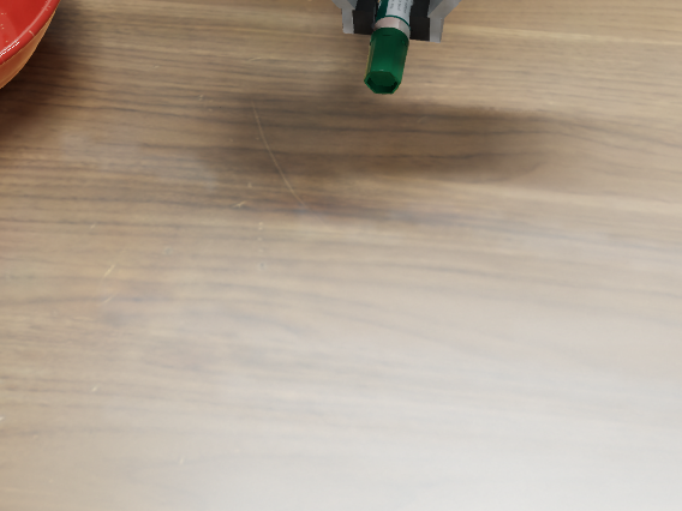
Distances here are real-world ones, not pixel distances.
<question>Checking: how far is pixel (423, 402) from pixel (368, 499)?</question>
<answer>About 4.8 centimeters.</answer>
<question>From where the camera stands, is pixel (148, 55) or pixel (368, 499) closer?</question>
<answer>Pixel (368, 499).</answer>
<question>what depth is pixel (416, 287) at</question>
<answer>About 50.1 centimeters.</answer>
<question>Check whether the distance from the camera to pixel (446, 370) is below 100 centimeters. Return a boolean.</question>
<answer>True</answer>
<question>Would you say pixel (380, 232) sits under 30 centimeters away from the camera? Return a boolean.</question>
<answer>False</answer>
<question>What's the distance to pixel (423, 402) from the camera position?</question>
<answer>About 47.0 centimeters.</answer>
